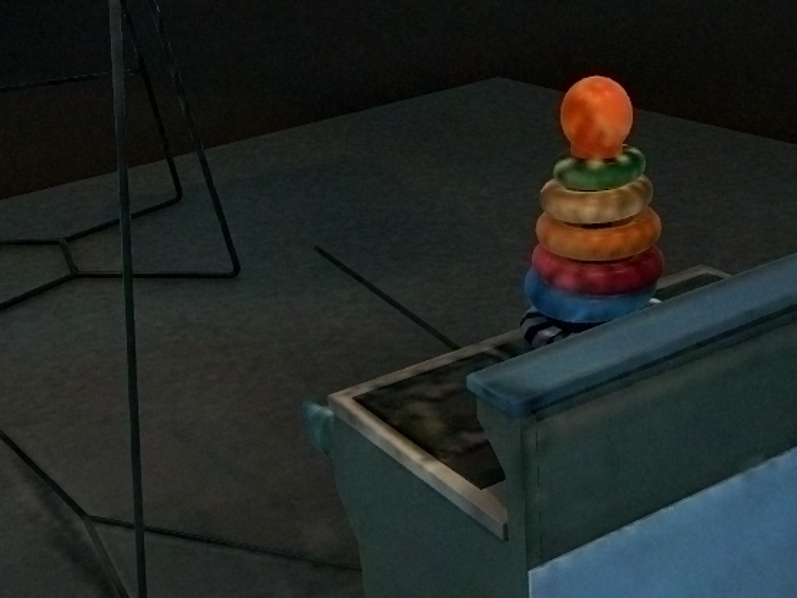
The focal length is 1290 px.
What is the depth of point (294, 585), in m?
1.348
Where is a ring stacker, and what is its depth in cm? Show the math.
Location: (594, 179)
Endpoints: (543, 209), (659, 221)
Apparent size = sqrt((659 - 543)^2 + (221 - 209)^2) = 117 px
Physical size ≈ 8.1 cm
Distance from the camera = focal length * physical size / apparent size = 1290 * 8.1 / 117 = 89.3 cm
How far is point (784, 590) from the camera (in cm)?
87.6
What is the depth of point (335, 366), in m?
1.830
